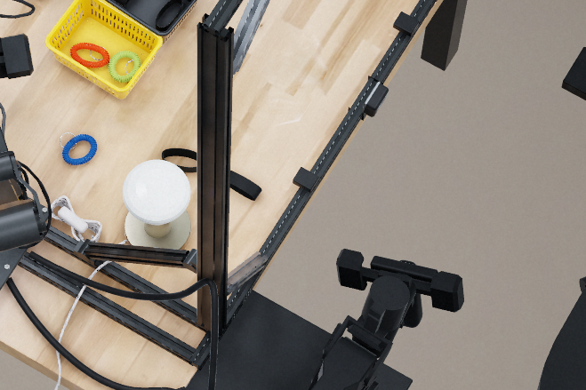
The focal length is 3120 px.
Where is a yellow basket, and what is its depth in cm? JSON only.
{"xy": [101, 76], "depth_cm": 476.9}
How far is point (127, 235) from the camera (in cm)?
466.0
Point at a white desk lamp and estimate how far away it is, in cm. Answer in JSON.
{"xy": [164, 202], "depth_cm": 451.3}
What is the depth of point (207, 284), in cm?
439.7
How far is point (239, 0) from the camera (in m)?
3.62
